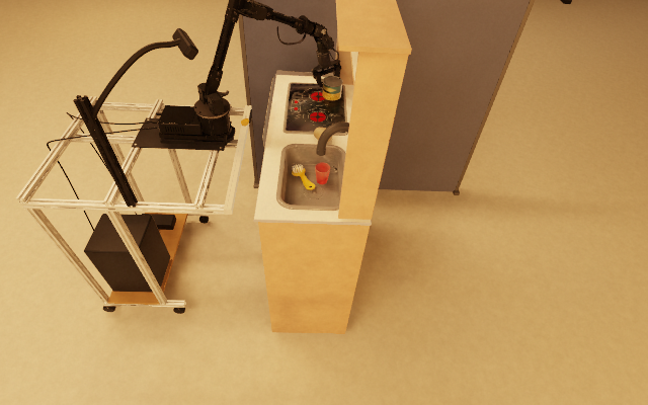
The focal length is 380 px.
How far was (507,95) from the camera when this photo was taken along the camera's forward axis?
8.522 feet

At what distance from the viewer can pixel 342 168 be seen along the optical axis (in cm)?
102.5

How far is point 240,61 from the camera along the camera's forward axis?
8.940 feet

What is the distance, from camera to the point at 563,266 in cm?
167.1

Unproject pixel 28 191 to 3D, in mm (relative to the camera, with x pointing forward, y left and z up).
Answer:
(964, 756, 27)

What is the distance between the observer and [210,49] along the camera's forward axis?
111.08 inches

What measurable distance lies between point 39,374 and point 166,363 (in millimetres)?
412

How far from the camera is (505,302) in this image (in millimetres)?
1540

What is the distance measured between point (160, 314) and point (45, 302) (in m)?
0.448

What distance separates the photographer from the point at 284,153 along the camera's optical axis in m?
1.048

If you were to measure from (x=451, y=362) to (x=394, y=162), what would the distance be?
897 millimetres

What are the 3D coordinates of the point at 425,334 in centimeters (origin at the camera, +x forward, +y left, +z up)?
(143.2, -38.7, -50.2)

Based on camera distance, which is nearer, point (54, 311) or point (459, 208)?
point (54, 311)

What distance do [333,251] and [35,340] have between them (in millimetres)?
1162

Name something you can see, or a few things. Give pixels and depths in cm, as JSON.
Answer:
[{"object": "tin can", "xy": [329, 85], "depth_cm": 120.2}]

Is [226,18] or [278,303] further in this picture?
[278,303]

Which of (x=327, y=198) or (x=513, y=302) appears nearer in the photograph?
(x=327, y=198)

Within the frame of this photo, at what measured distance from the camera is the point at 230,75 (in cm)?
259.0
